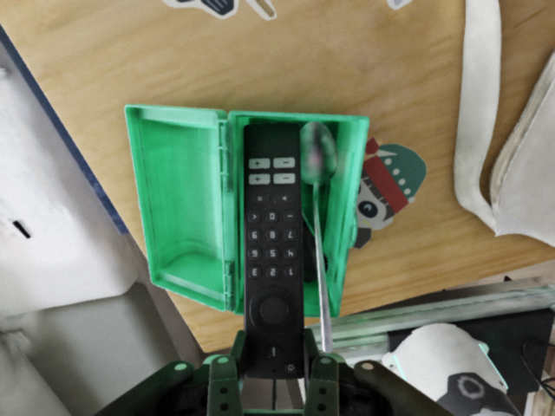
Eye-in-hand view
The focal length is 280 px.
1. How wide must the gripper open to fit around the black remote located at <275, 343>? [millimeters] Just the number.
36
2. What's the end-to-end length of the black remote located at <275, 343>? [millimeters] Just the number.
157
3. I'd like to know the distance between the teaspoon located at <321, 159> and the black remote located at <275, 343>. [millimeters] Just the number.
130
